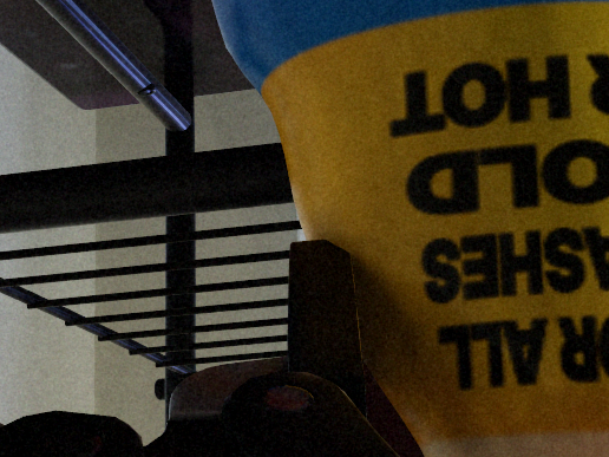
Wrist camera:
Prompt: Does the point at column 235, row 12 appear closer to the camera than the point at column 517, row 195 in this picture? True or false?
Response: False

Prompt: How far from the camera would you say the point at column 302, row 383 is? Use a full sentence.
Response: Measured from the camera, the point at column 302, row 383 is 12.5cm away.

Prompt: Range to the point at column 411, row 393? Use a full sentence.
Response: Relative to the camera, the point at column 411, row 393 sits at a depth of 15.5cm.

